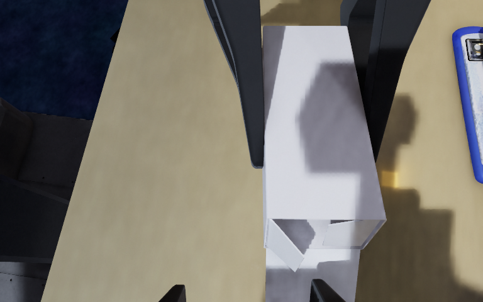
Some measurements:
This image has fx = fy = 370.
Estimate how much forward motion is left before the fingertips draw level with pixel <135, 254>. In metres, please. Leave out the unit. 0.120
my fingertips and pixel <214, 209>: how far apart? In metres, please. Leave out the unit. 0.150
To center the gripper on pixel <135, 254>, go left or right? left
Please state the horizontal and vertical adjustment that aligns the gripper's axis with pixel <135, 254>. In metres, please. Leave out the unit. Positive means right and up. [-0.074, -0.077]
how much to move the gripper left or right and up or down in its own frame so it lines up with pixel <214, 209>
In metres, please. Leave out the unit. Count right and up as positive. [-0.021, -0.053]
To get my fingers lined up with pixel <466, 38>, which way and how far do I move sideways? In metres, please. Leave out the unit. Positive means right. 0.170
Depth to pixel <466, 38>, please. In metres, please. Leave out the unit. 0.283
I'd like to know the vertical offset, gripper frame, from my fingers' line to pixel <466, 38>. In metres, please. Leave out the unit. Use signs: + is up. 0.054
